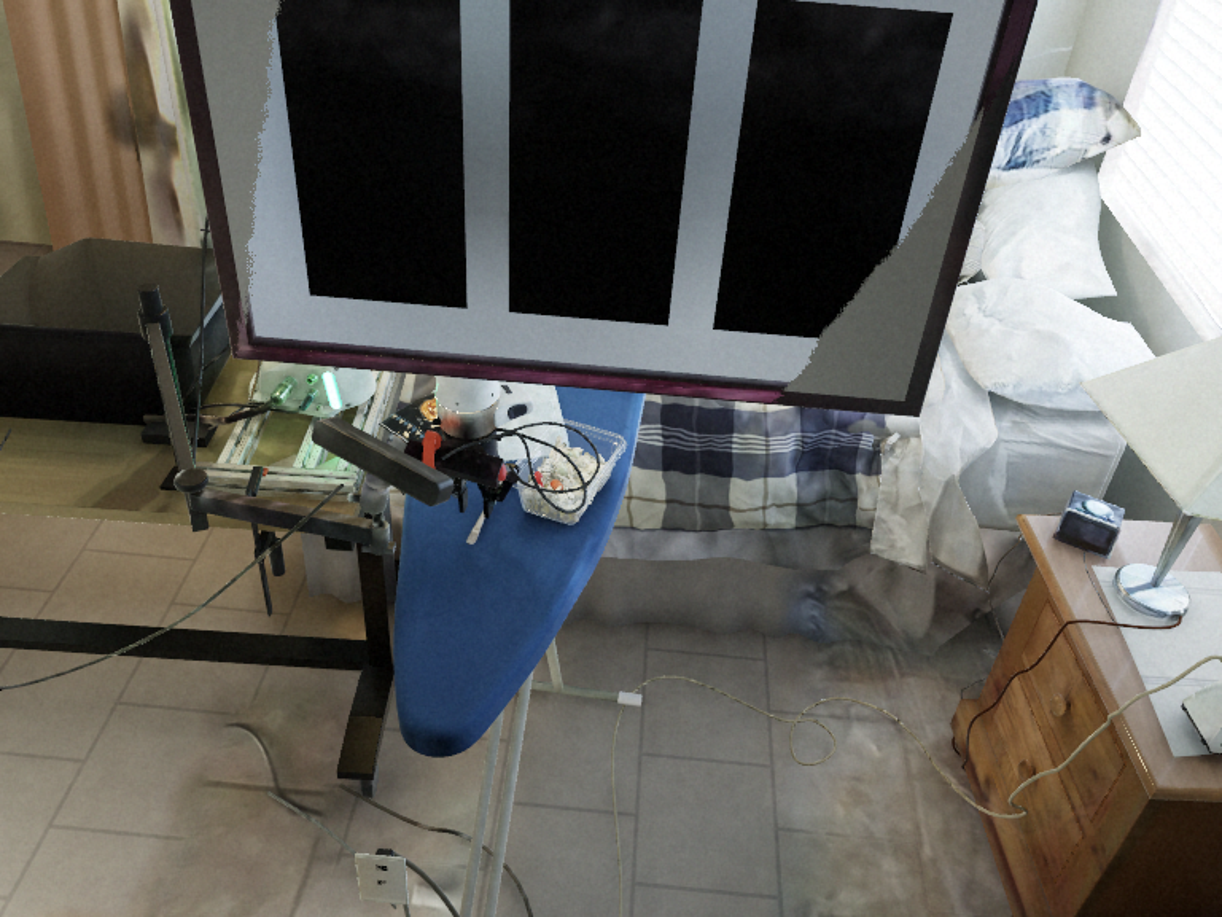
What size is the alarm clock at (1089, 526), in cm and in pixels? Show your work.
True size ≈ 10.0 cm
Opposite edges: (1081, 549), (1099, 500)
Size in the image = sqrt((1099 - 1081)^2 + (549 - 500)^2) = 52 px
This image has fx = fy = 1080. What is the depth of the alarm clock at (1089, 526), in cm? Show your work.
Depth = focal length * true size / size in the image = 1080 * 10.0 / 52 = 207.7 cm
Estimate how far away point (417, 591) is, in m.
1.524
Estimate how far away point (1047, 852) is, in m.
2.051
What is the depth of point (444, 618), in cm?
148.1
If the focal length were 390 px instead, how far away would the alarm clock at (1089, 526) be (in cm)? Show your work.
Depth = focal length * true size / size in the image = 390 * 10.0 / 52 = 75.0 cm
